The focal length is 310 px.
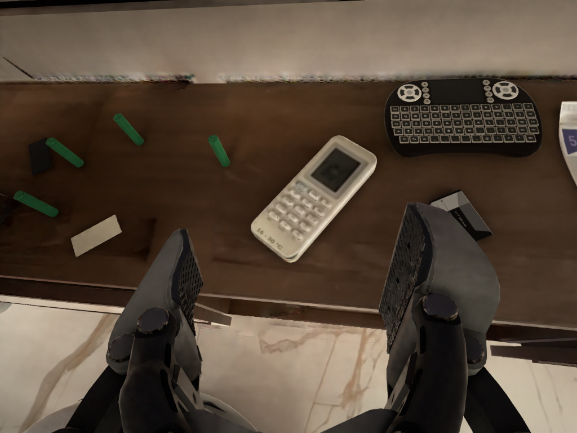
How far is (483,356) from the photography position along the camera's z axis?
0.077 m

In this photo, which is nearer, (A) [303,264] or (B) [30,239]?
(A) [303,264]

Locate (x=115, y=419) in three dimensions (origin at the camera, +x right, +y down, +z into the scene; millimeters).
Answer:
(-45, 53, 80)

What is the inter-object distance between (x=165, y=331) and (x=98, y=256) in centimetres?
28.7

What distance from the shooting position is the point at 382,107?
350 mm

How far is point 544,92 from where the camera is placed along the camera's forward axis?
335 mm

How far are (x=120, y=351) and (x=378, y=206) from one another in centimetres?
26.3

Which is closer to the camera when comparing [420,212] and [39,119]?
[420,212]

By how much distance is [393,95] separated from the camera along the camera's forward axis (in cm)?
33.1

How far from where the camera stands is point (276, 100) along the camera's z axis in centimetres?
37.1

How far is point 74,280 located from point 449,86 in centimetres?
43.7

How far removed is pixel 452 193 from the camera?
29.4 cm

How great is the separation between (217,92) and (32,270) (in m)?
0.284

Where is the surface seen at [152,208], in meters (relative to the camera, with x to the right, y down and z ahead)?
(-0.146, -0.008, 0.329)

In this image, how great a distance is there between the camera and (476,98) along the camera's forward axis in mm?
317

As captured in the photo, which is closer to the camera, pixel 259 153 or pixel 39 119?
pixel 259 153

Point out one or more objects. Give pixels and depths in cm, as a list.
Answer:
- white air conditioner remote (300, 227): 28.1 cm
- black mini keyboard remote (429, 122): 31.0 cm
- black remote battery cover (41, 160): 37.0 cm

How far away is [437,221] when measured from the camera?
87mm
